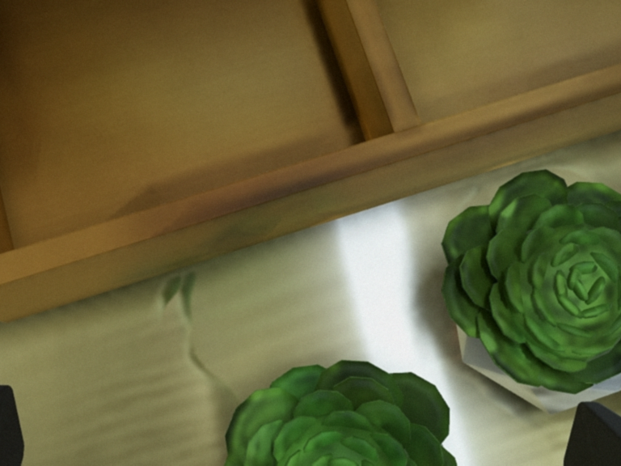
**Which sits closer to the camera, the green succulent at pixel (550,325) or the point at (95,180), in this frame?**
the green succulent at pixel (550,325)

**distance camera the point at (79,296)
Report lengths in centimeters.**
23.6 cm

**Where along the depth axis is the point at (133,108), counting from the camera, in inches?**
10.1 in

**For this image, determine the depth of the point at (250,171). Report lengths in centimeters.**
25.0 cm

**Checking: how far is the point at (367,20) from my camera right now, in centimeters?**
21.5 cm

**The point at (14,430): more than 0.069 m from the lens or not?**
yes

